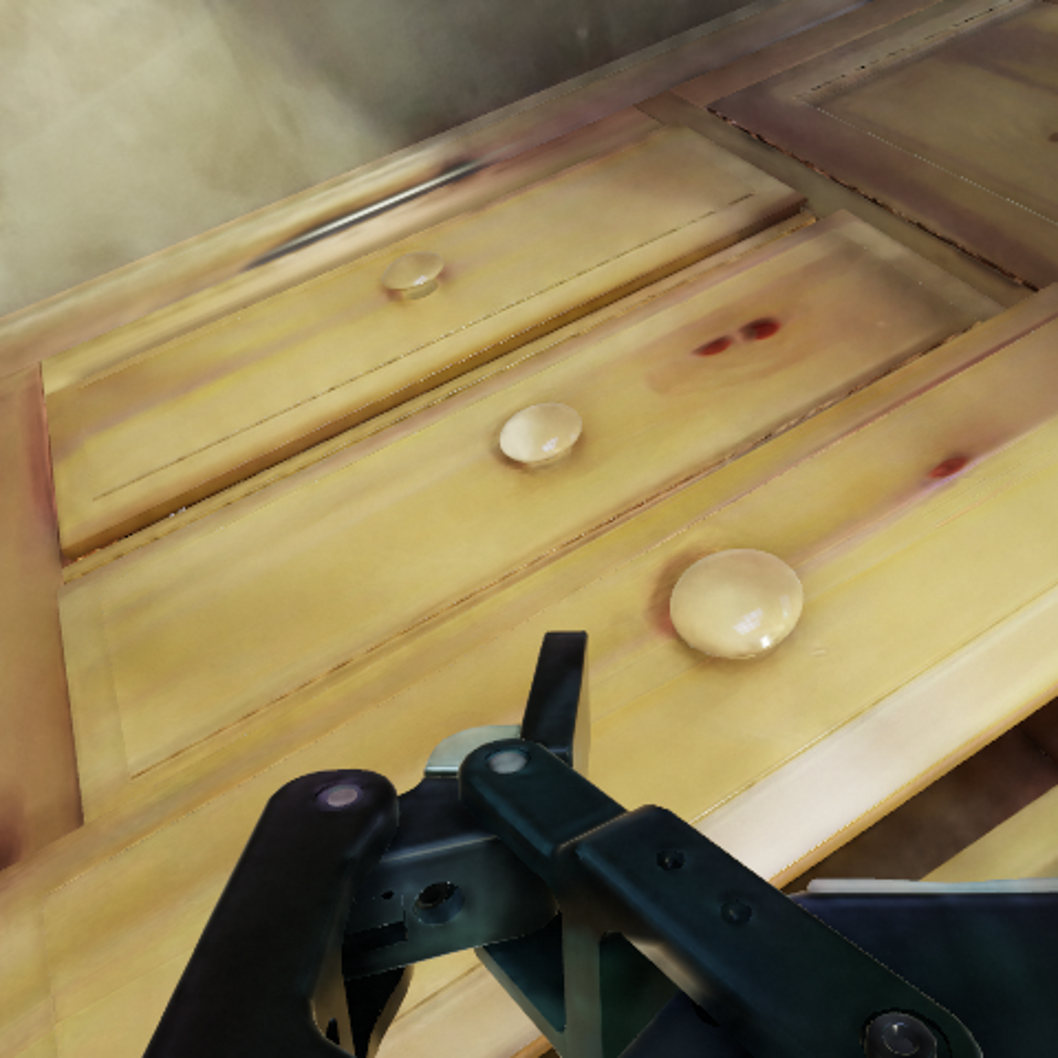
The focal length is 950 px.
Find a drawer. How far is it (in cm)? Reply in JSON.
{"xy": [102, 439], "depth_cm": 61.7}
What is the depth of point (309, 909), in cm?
8.9
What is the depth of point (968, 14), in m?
0.839
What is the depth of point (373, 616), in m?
0.459
